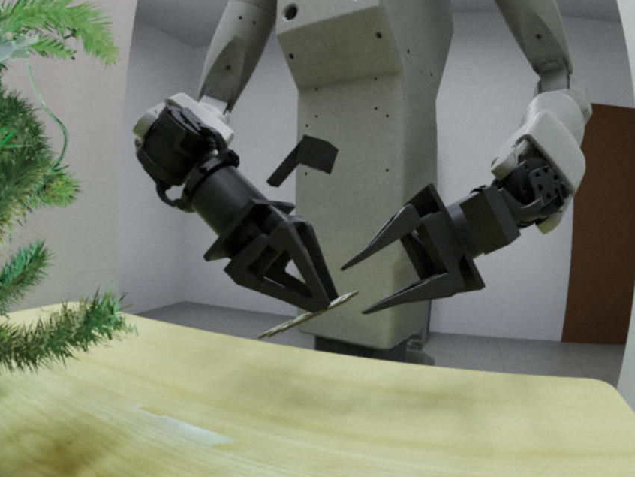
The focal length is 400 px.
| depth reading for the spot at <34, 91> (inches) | 5.6 |
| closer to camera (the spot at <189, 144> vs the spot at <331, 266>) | spot at <189, 144> |
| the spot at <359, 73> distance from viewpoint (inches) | 21.4 |
